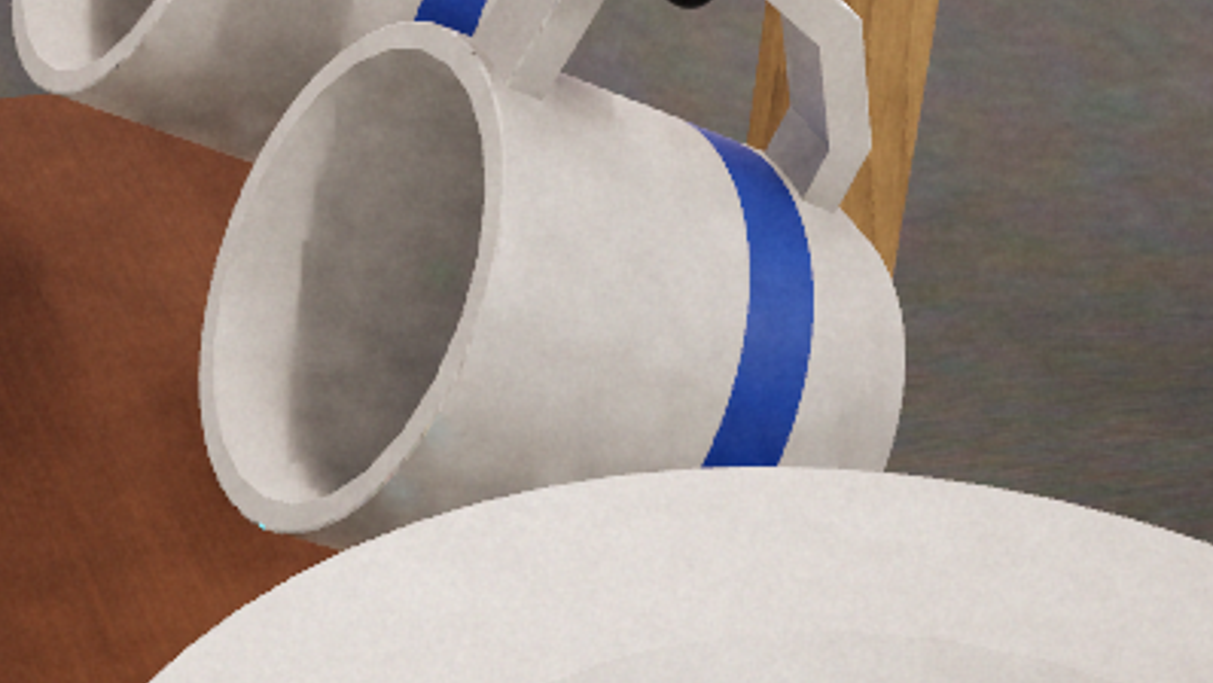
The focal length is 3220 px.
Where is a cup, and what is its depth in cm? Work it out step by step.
Pixel: (720, 327)
Edge pixels: (228, 223), (867, 129)
Size in pixels = √((867 - 228)² + (223 - 129)²) = 646 px
Actual size ≈ 7.2 cm
Depth = focal length · actual size / size in pixels = 3220 · 7.2 / 646 = 35.9 cm
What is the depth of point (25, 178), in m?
0.657
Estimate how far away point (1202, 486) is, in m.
0.603
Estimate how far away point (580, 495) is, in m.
0.246
